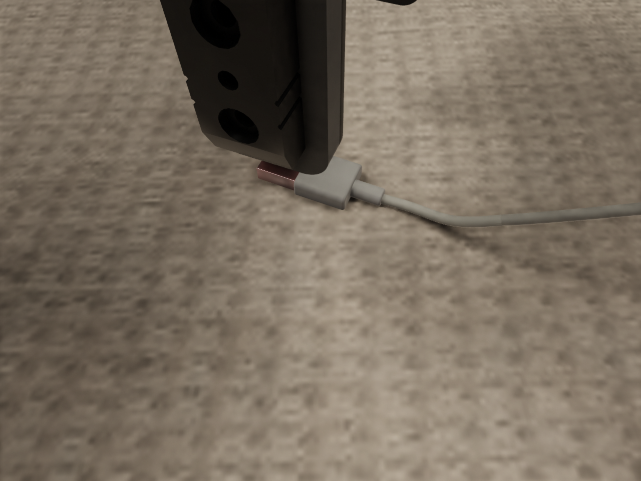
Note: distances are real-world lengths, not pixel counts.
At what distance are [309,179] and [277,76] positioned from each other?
0.073 metres

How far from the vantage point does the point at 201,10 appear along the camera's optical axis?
0.184 feet

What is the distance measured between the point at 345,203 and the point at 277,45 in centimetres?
7.7

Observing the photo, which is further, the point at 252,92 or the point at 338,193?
the point at 338,193

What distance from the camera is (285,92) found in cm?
6.2

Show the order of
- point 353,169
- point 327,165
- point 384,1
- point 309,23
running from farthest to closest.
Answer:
point 353,169, point 384,1, point 327,165, point 309,23

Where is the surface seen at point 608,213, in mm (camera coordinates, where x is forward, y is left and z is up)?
(107, -65, 6)

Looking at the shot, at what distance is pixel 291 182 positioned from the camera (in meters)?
0.132

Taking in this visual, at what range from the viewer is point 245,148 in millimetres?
72

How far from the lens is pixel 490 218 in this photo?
0.118 m

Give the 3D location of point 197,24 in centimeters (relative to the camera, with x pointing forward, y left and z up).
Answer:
(5.6, 1.5, 2.6)

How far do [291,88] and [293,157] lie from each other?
0.039 ft

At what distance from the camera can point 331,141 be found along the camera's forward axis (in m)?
0.075

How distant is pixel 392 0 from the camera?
110mm

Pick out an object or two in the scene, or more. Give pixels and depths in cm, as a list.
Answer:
- thin cable (415, 208): 12.7 cm

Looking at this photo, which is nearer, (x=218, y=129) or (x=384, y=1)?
(x=218, y=129)

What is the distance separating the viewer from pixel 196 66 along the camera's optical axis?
0.061m
